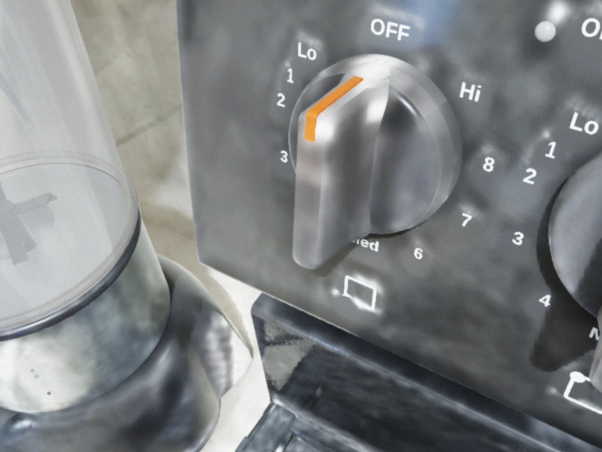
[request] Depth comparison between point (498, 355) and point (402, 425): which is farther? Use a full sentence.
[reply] Given point (498, 355) and point (402, 425), the farther one from the lens is point (402, 425).
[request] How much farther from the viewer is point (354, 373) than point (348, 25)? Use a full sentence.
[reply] Compared with point (348, 25), point (354, 373) is farther from the lens by 12.0 centimeters.
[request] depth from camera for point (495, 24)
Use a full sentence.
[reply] Along the camera's viewing axis, point (495, 24) is 13.7 centimeters out.
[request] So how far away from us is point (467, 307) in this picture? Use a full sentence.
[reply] The depth of point (467, 307) is 17.6 centimeters.
